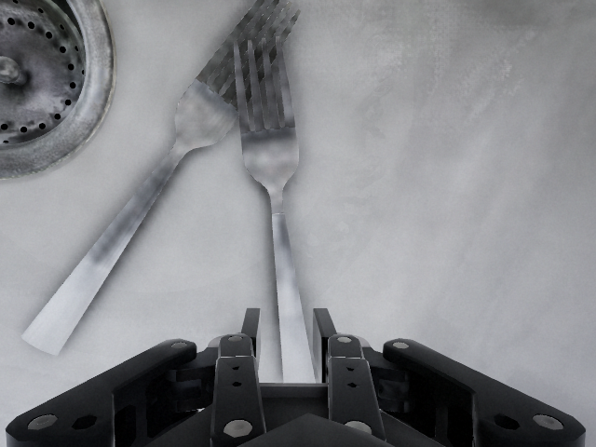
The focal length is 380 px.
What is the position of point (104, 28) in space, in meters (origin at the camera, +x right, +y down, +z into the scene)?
(-0.086, -0.087, 0.167)

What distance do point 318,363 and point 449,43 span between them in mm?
168

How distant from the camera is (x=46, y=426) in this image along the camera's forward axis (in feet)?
0.280

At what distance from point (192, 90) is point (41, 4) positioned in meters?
0.089

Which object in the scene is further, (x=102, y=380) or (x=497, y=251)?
(x=497, y=251)

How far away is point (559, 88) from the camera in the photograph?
0.613 feet

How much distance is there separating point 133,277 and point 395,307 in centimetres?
14.1

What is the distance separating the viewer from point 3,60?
179mm

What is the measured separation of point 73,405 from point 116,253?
9.8 cm

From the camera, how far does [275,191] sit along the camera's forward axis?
0.189m

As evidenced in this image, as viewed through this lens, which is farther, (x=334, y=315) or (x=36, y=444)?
(x=334, y=315)

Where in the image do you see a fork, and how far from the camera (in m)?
(281, 145), 0.191 m

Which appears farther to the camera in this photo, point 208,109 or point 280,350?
point 280,350

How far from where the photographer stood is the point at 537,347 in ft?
0.532

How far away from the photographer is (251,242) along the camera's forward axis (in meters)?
0.203

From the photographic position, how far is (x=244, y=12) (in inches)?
6.94

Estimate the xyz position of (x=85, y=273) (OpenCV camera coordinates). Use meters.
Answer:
(-0.103, 0.024, 0.180)

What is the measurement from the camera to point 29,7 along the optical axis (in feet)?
0.616
